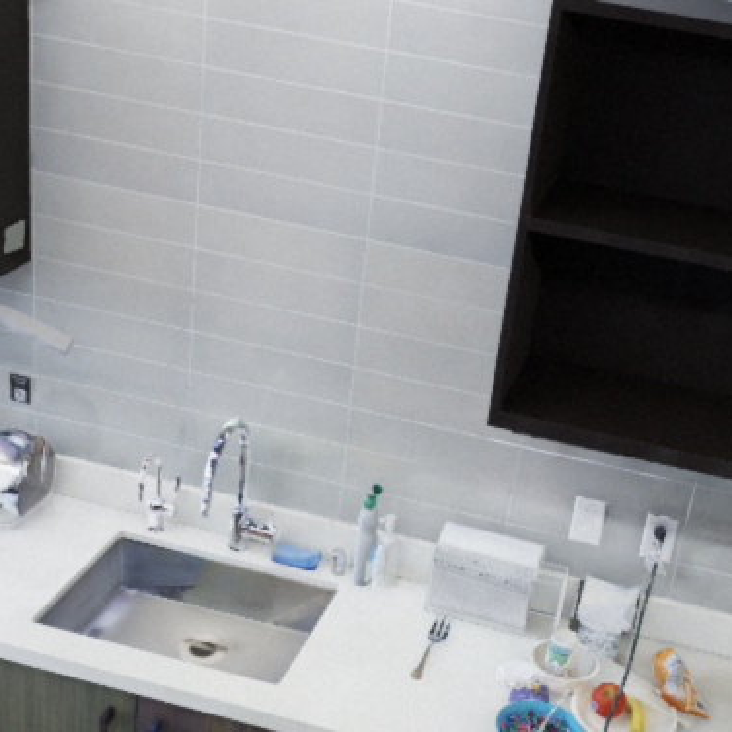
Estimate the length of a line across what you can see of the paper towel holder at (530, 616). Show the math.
Real size ≈ 31.5 cm
Edges: (428, 578), (562, 604)
Apparent size = sqrt((562 - 428)^2 + (604 - 578)^2) = 136 px
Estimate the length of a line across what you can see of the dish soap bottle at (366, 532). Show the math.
Real size ≈ 24.1 cm
Edges: (361, 585), (372, 487)
Apparent size = sqrt((372 - 361)^2 + (585 - 487)^2) = 99 px
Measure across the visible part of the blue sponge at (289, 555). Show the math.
Real size ≈ 12.2 cm
Edges: (270, 551), (319, 562)
Apparent size = sqrt((319 - 270)^2 + (562 - 551)^2) = 50 px
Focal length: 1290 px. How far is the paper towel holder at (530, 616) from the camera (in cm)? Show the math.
Depth = focal length * real size / apparent size = 1290 * 31.5 / 136 = 298.8 cm
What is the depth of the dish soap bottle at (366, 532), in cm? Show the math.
Depth = focal length * real size / apparent size = 1290 * 24.1 / 99 = 314.0 cm
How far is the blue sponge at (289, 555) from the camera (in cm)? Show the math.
Depth = focal length * real size / apparent size = 1290 * 12.2 / 50 = 314.8 cm
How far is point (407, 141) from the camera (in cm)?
272.0
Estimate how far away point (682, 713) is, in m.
2.767
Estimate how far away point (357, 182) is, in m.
2.779
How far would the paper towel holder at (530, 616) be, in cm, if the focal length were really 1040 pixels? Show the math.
Depth = focal length * real size / apparent size = 1040 * 31.5 / 136 = 240.9 cm
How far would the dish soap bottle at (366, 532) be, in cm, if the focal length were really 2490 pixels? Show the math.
Depth = focal length * real size / apparent size = 2490 * 24.1 / 99 = 606.2 cm
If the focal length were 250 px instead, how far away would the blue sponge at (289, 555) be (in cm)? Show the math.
Depth = focal length * real size / apparent size = 250 * 12.2 / 50 = 61.0 cm
